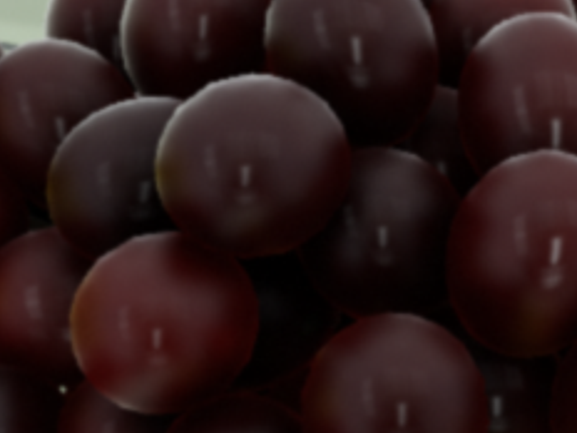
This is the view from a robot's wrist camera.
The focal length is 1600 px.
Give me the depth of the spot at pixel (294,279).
The depth is 0.175 meters.
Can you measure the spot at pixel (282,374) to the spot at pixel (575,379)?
Estimated: 0.037 meters.
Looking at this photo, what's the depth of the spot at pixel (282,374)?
It's roughly 0.177 meters from the lens.
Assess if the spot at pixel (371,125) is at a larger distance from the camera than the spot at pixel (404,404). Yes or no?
yes
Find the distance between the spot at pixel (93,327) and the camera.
The spot at pixel (93,327) sits about 0.157 meters away.
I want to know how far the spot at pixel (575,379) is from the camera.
I'd say 0.154 meters.
